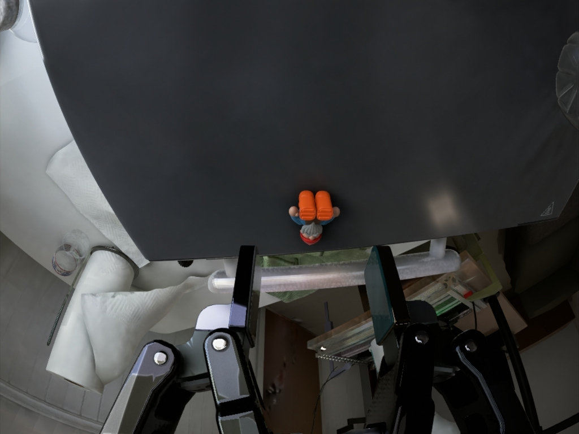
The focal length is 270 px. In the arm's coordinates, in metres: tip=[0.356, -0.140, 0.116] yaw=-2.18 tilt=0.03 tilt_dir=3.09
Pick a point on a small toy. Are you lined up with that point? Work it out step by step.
Small toy: pixel (320, 214)
Where the gripper would land: (310, 215)
Error right in the image ≈ 0.003 m
Error up in the image ≈ 0.007 m
Image right, in the arm's axes = (cos(yaw), sin(yaw)) = (cos(-2.18), sin(-2.18)) = (-0.572, -0.820)
Image up, in the arm's axes = (-sin(yaw), cos(yaw)) = (0.820, -0.572)
Move = error right * image right + error up * image up = 0.003 * (-0.572, -0.820) + 0.007 * (0.820, -0.572) = (0.004, -0.006) m
New position = tip + move = (0.356, -0.140) + (0.004, -0.006) = (0.360, -0.146) m
Distance to move = sqrt(0.004^2 + (-0.006)^2) = 0.007 m
Lined up (within 0.02 m)? 0.007 < 0.02, so yes
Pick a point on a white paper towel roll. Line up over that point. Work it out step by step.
White paper towel roll: pixel (101, 325)
Where the gripper would land: (310, 215)
Error right in the image ≈ -0.331 m
Error up in the image ≈ -0.284 m
Image right, in the arm's axes = (cos(yaw), sin(yaw)) = (cos(-2.18), sin(-2.18)) = (-0.572, -0.820)
Image up, in the arm's axes = (-sin(yaw), cos(yaw)) = (0.820, -0.572)
Move = error right * image right + error up * image up = -0.331 * (-0.572, -0.820) + (-0.284) * (0.820, -0.572) = (-0.044, 0.434) m
New position = tip + move = (0.356, -0.140) + (-0.044, 0.434) = (0.312, 0.294) m
Distance to move = sqrt((-0.044)^2 + 0.434^2) = 0.436 m
Already lined up (within 0.02 m)? 0.436 >= 0.02, so no
